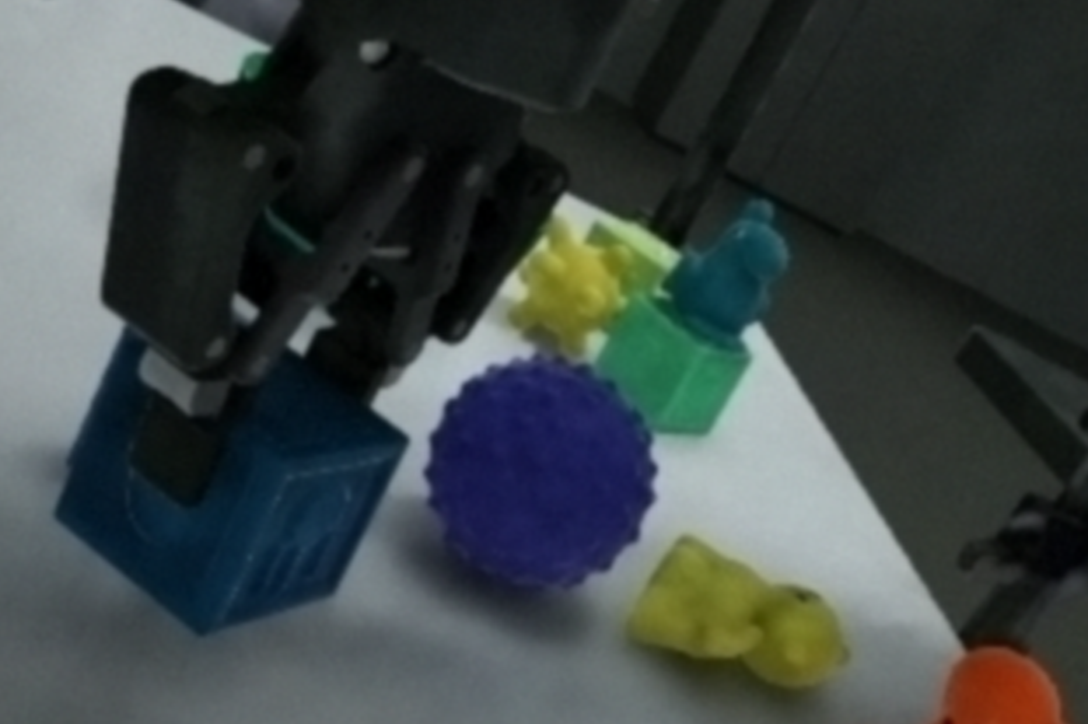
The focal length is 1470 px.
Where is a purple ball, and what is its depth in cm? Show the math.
Position in the image: (571, 466)
Endpoints: (526, 360), (554, 583)
Size in the image = √((554 - 526)² + (583 - 360)²) = 225 px
True size ≈ 8.0 cm
Distance = focal length × true size / size in the image = 1470 × 8.0 / 225 = 52.3 cm
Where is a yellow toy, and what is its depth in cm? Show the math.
Position in the image: (788, 624)
Endpoints: (650, 580), (835, 667)
Size in the image = √((835 - 650)² + (667 - 580)²) = 204 px
True size ≈ 8.4 cm
Distance = focal length × true size / size in the image = 1470 × 8.4 / 204 = 60.5 cm
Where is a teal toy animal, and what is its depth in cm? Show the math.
Position in the image: (725, 288)
Endpoints: (696, 335), (756, 203)
Size in the image = √((756 - 696)² + (335 - 203)²) = 145 px
True size ≈ 7.6 cm
Distance = focal length × true size / size in the image = 1470 × 7.6 / 145 = 77.0 cm
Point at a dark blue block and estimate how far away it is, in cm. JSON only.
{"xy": [194, 568], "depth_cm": 36.1}
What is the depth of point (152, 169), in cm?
29.6
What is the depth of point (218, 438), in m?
0.348
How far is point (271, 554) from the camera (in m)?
0.369
